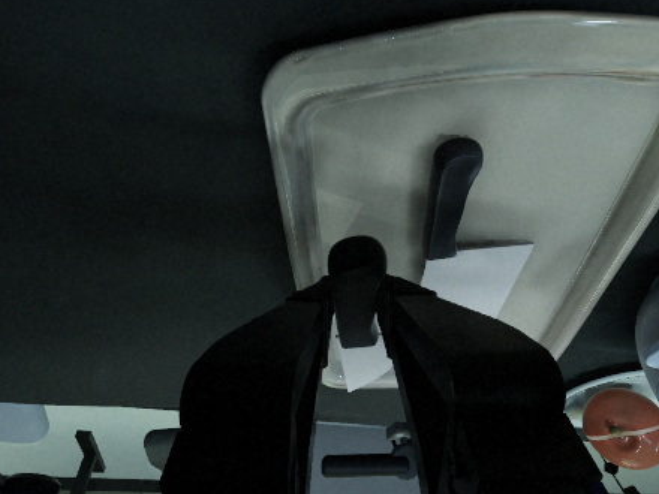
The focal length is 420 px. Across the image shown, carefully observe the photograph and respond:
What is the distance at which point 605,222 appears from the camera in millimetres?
180

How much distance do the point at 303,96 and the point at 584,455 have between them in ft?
0.37

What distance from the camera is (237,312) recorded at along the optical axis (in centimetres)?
23.0

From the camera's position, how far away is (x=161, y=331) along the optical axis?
0.795 feet

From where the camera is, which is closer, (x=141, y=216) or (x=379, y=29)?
(x=379, y=29)

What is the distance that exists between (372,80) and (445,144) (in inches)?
1.51

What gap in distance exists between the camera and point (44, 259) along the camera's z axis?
19.7cm

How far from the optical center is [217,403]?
7.2 cm

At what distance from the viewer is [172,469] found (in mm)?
65

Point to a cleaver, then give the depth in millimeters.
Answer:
(481, 270), 194 millimeters

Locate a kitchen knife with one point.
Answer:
(352, 264)

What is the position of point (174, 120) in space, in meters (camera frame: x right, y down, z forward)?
(-0.053, -0.044, 0.146)

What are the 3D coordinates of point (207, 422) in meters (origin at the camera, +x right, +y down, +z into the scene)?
(-0.021, 0.030, 0.072)

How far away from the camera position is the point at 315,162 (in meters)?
0.16

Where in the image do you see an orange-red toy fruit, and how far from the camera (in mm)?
(617,416), 279 mm

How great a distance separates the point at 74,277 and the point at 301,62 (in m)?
0.16

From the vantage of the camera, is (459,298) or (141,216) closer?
(141,216)

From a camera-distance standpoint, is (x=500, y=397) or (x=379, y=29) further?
(x=379, y=29)

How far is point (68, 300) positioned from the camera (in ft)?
0.72

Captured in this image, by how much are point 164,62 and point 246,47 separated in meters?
0.03
